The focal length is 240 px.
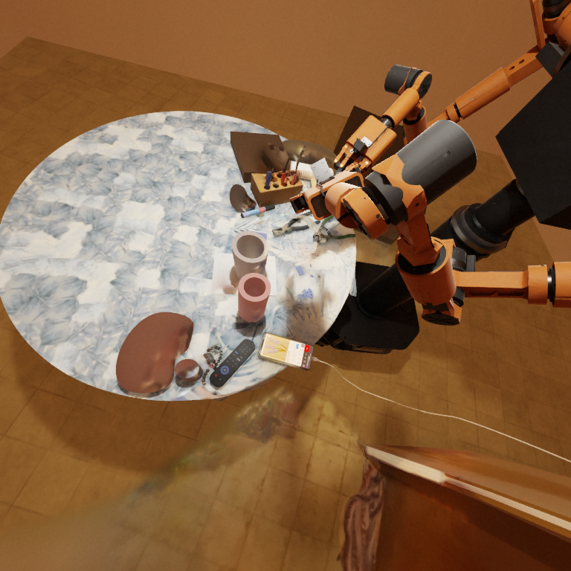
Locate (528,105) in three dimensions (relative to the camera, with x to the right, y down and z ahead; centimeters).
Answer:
(53.4, -39.5, 52.0)

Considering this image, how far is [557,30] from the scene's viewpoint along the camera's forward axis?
1.764 ft

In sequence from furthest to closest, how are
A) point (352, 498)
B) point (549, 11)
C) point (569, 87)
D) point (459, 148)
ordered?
point (352, 498)
point (549, 11)
point (569, 87)
point (459, 148)

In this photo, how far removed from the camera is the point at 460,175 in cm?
19.4

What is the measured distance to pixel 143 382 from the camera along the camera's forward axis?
1.896 feet

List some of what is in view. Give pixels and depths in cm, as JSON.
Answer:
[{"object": "grey hollow cylinder", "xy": [242, 244], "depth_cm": 69.6}, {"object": "black remote control", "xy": [232, 367], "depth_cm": 64.0}, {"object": "smartphone", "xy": [302, 359], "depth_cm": 69.1}, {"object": "pink cylindrical cup", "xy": [251, 282], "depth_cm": 62.3}]

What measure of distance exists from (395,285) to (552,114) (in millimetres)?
592

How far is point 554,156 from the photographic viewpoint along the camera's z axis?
46.0 centimetres

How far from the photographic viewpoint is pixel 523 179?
510 millimetres

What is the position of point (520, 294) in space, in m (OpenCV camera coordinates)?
(0.372, 0.014, 0.374)

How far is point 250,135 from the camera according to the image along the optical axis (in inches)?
39.33

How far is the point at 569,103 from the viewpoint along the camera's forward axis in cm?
44.7

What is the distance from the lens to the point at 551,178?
460 mm

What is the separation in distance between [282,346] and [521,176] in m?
0.692

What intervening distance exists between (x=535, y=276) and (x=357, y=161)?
0.413m

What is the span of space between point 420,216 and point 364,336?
100.1cm

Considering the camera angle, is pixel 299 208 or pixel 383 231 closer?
pixel 383 231

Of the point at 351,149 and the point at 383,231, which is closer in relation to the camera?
the point at 383,231
